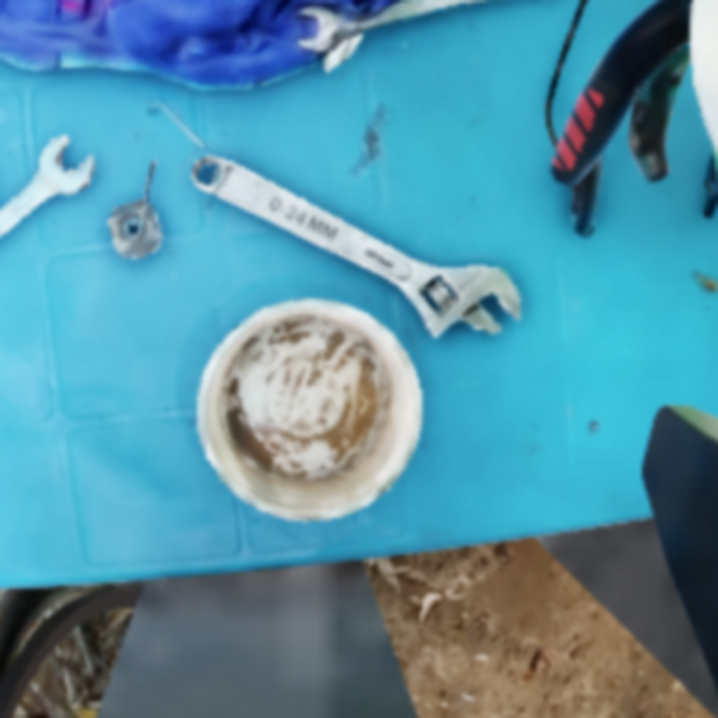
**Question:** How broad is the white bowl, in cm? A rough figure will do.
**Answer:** 11 centimeters.

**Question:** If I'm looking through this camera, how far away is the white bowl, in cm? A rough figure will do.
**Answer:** 50 centimeters.

